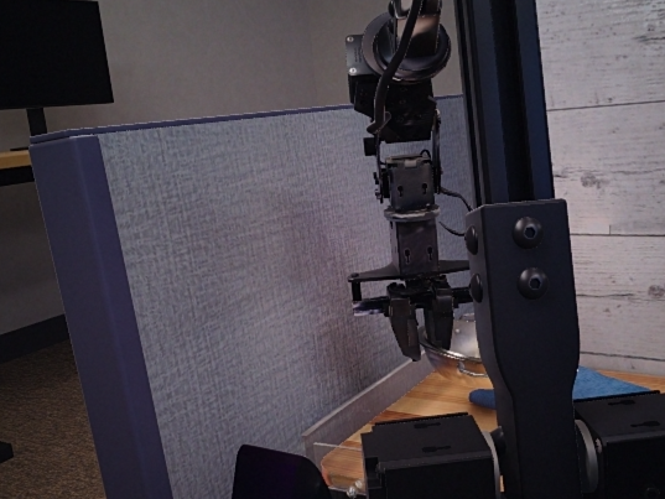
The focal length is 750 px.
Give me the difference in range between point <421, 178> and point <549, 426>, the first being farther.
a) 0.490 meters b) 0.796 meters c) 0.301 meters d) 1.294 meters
c)

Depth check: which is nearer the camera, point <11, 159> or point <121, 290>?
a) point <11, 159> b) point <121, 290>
b)

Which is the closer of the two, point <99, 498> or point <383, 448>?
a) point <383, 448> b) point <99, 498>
a)

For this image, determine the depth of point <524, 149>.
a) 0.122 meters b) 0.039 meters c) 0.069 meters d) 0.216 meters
d)

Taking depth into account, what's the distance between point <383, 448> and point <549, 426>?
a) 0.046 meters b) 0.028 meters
a)

